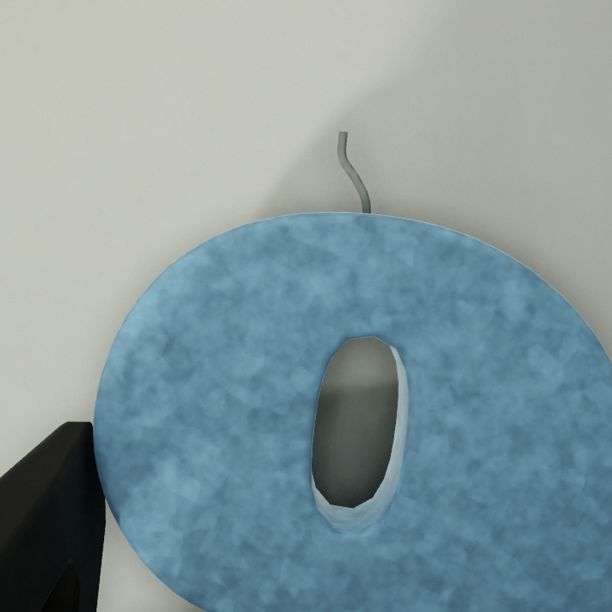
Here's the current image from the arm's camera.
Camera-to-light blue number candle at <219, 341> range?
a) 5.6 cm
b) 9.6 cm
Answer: b)
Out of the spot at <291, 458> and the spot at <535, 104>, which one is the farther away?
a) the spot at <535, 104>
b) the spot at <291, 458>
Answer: a)
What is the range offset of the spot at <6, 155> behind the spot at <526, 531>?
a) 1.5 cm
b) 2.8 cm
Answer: b)
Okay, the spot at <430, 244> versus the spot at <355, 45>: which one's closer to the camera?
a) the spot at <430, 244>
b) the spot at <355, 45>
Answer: a)
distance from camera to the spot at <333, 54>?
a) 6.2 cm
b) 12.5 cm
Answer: b)
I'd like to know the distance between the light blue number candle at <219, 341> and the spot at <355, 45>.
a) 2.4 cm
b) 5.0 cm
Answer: b)
